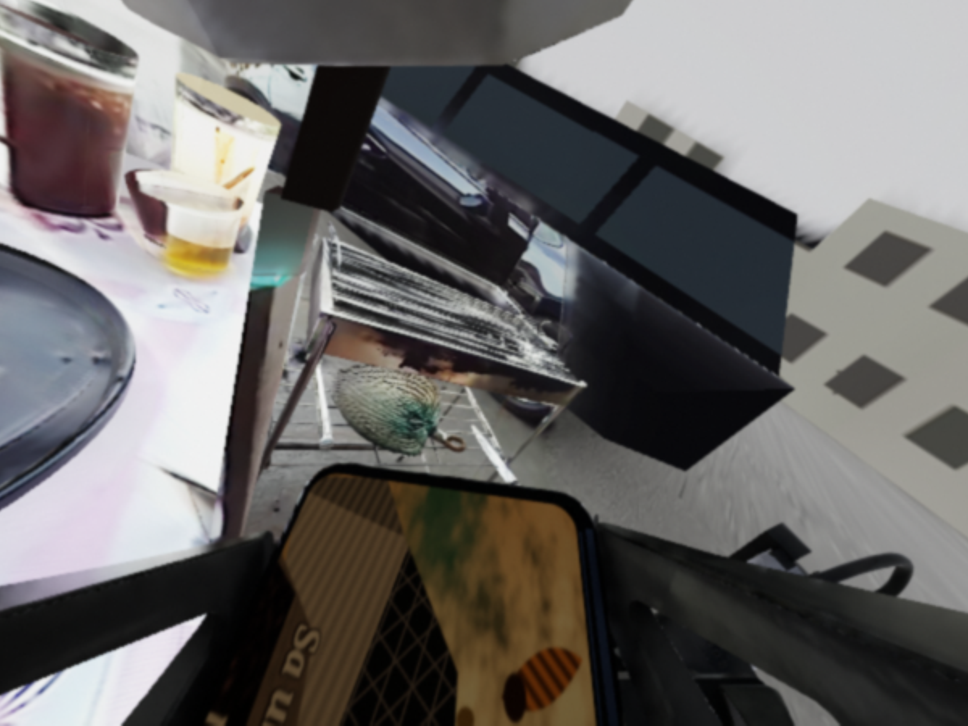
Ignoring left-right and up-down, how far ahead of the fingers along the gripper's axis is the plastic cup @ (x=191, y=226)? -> I'd say 23.3 cm.
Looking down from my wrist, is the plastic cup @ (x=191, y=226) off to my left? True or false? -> true
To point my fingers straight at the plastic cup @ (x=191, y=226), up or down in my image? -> Nudge it up.
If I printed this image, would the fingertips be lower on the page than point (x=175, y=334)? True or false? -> True.
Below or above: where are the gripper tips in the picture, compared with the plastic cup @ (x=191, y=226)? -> The gripper tips appear below the plastic cup @ (x=191, y=226) in the picture.
